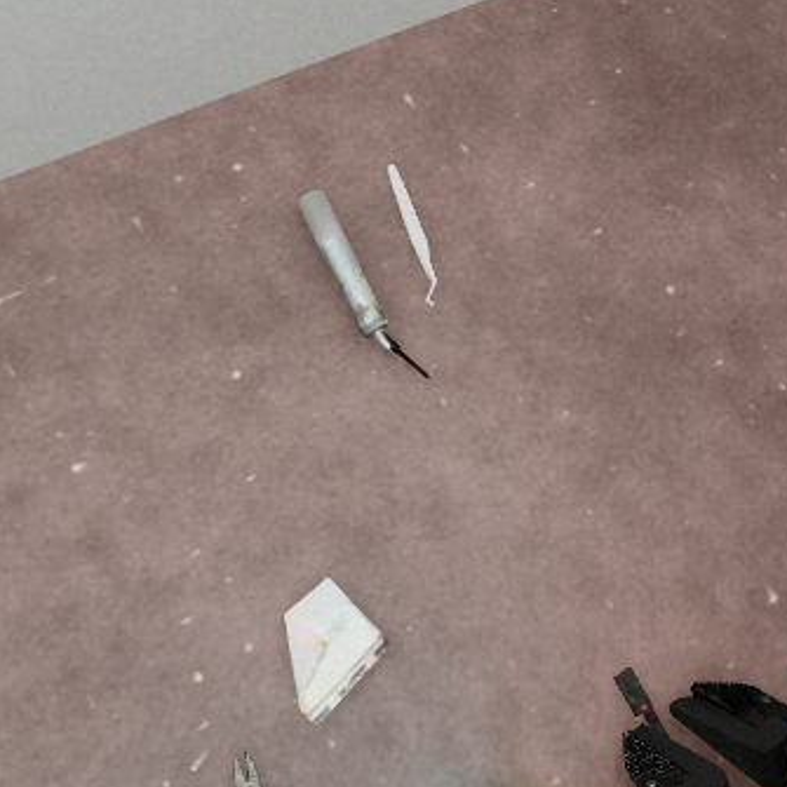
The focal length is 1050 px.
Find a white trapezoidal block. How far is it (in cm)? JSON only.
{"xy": [318, 658], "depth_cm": 61.9}
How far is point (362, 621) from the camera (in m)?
0.634
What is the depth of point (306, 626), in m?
0.625
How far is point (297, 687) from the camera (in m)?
0.611
